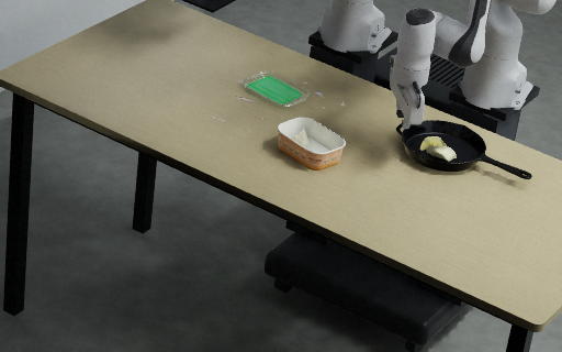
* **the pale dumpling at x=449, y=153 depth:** 4.47 m
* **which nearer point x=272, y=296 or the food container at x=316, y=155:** The food container at x=316, y=155
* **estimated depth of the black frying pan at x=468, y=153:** 4.52 m
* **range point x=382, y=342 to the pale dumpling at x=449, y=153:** 0.80 m
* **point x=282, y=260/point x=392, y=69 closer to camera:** Point x=392, y=69
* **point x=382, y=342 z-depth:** 5.06 m
